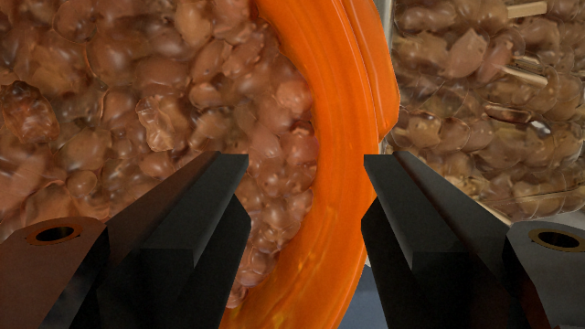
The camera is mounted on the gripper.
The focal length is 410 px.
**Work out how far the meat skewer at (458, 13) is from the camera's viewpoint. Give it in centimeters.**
27.4

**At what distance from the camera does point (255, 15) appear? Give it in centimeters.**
26.2

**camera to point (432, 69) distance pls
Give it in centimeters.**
27.9

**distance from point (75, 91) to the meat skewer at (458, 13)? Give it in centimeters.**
26.1

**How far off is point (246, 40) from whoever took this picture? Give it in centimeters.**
25.9

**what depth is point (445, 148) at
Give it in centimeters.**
29.4

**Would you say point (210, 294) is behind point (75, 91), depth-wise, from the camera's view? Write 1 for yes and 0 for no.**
0

